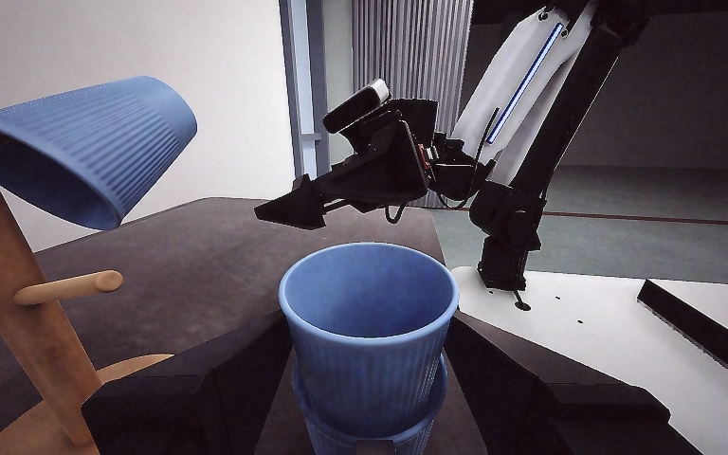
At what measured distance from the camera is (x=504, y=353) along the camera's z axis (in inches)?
3.13

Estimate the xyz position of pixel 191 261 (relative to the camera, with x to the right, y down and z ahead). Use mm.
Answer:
(-312, 61, 454)

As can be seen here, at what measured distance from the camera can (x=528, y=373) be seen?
69 mm

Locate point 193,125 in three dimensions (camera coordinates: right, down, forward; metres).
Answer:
(-0.150, -0.090, 0.221)

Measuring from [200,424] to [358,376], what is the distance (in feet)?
0.159

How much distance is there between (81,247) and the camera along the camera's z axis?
1.644 feet

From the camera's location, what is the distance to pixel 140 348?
0.274m

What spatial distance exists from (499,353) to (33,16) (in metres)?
0.866

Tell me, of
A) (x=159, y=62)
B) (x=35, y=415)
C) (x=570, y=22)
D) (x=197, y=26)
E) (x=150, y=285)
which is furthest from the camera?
(x=197, y=26)

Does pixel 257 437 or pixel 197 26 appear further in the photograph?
pixel 197 26

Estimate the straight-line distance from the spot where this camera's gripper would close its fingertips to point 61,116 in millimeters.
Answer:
206

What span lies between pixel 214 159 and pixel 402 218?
728mm

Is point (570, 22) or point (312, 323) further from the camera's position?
point (570, 22)

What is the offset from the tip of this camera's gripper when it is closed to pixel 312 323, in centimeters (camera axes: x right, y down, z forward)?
(-3.2, 0.9, 0.4)

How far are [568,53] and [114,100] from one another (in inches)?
16.69

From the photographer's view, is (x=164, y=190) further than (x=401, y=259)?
Yes

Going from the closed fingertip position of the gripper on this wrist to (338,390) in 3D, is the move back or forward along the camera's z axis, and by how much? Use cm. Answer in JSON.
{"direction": "back", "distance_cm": 4.3}

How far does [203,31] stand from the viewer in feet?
2.724

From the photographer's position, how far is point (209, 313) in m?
0.326

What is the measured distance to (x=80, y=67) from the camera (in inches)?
20.81

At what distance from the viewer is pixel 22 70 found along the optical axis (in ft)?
1.478

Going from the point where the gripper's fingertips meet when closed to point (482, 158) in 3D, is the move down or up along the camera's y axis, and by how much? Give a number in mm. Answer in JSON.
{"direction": "up", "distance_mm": 132}

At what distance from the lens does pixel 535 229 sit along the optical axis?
1.085 feet

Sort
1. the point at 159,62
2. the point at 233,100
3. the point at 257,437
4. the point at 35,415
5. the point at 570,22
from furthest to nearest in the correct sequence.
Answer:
1. the point at 233,100
2. the point at 159,62
3. the point at 570,22
4. the point at 35,415
5. the point at 257,437

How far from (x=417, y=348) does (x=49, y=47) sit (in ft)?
2.739

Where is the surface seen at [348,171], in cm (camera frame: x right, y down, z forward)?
(-1.1, -3.8, 16.9)

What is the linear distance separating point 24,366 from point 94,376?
0.123 feet
